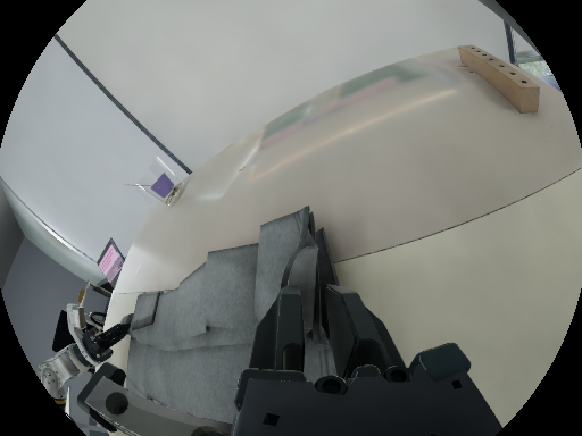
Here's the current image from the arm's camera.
the clear container at <155, 175> further from lens than the point at <140, 366>
Return a boolean. True
Which is farther away in this picture, the point at <199, 388> or the point at <304, 186>? The point at <304, 186>
how far apart the clear container at <155, 175> and the point at <487, 321>
Answer in mm. 636 millimetres
Pick the nearer of the point at <293, 48> and the point at <487, 321>. The point at <487, 321>
The point at <355, 94> is how far from the camera (mm)? 301 millimetres
